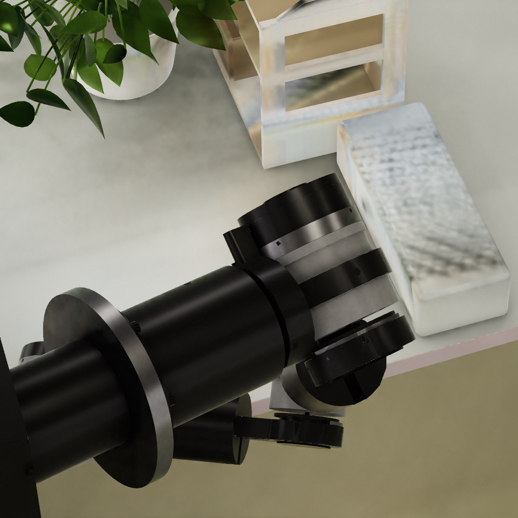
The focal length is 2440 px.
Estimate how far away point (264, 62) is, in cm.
275.6
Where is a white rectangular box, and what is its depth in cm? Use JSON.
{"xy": [407, 143], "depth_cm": 282.9}
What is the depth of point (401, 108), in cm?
286.5
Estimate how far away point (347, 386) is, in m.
2.151
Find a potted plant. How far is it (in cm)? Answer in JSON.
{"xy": [125, 62], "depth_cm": 288.9}
